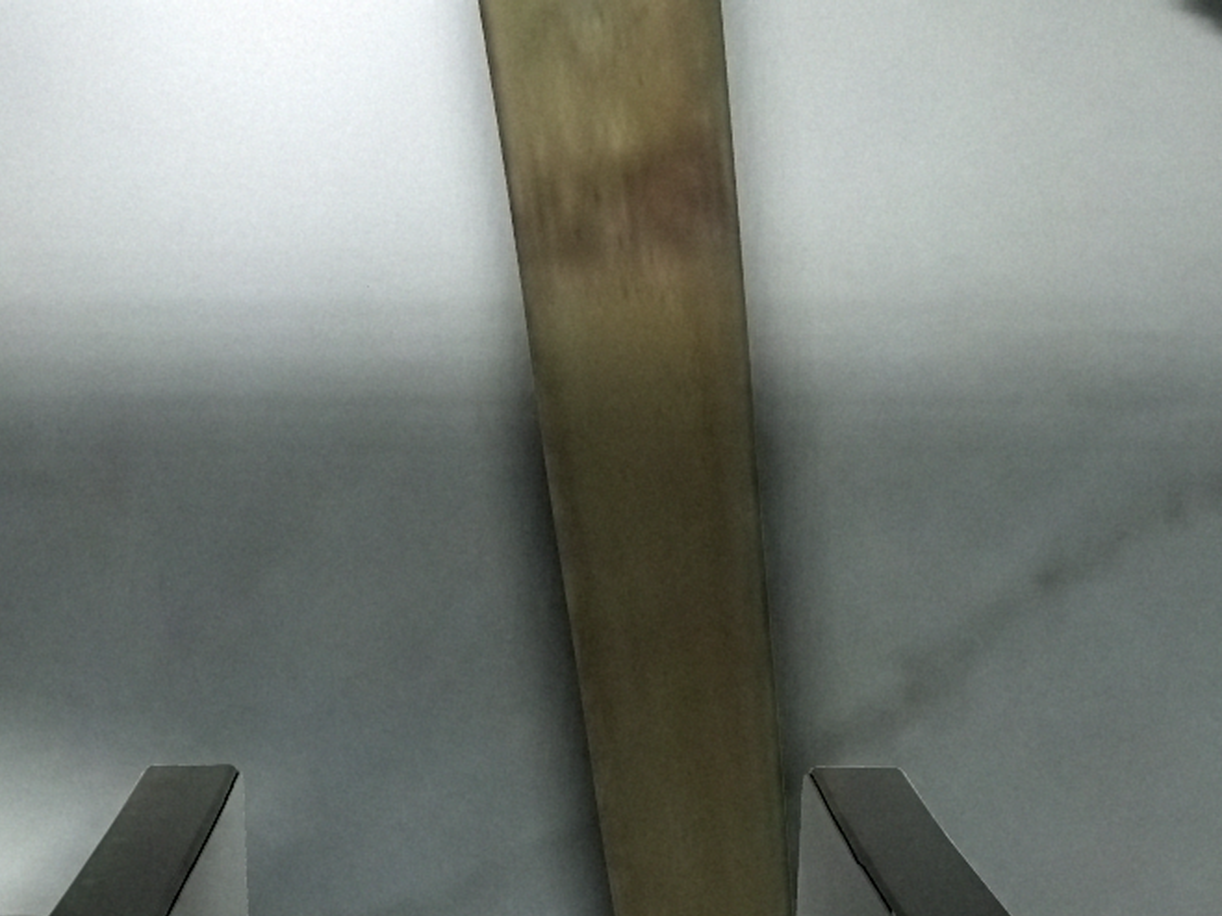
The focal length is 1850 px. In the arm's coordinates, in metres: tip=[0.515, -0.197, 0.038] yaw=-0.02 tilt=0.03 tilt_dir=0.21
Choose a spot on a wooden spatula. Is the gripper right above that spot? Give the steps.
Wooden spatula: pixel (622, 377)
Spot straight below the gripper: (494, 660)
Gap right in the picture ~ 0.013 m
Gap up in the picture ~ 0.032 m
Picture right, in the arm's axes = (cos(yaw), sin(yaw)) = (cos(-0.02), sin(-0.02)) = (1.000, -0.020)
Picture up, in the arm's axes = (-sin(yaw), cos(yaw)) = (0.020, 1.000)
Move = gap right * picture right + gap up * picture up = 0.013 * (1.000, -0.020) + 0.032 * (0.020, 1.000) = (0.014, 0.032) m
Goal = tip + move = (0.515, -0.197) + (0.014, 0.032) = (0.529, -0.165) m
Distance to move = sqrt(0.014**2 + 0.032**2) = 0.035 m
Lined up (within 0.02 m)? 0.035 >= 0.02, so no
